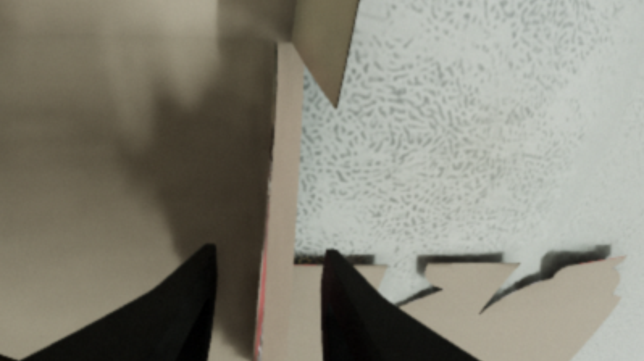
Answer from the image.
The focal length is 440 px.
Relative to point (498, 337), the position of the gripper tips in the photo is higher.
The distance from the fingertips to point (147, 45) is 3.3 inches.
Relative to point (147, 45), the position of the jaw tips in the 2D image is lower.
